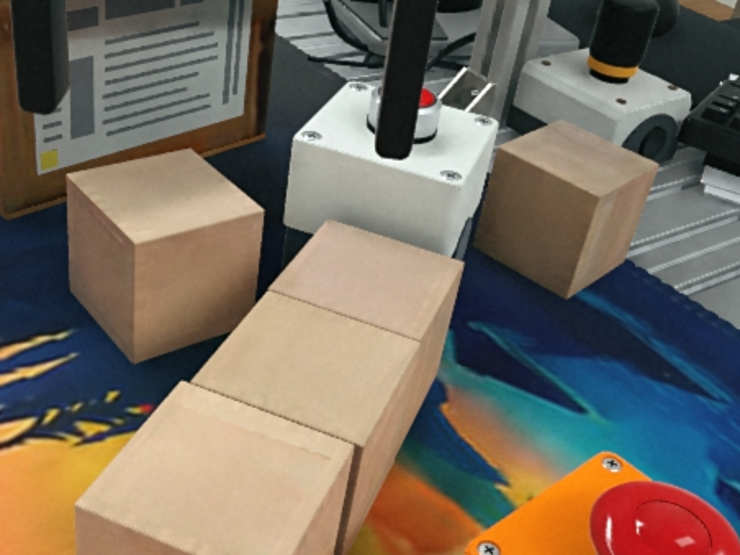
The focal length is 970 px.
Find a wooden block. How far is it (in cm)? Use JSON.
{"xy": [151, 262], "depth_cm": 37.1}
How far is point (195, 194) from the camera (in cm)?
39.6
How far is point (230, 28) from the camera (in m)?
0.510
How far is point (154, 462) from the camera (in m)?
0.273
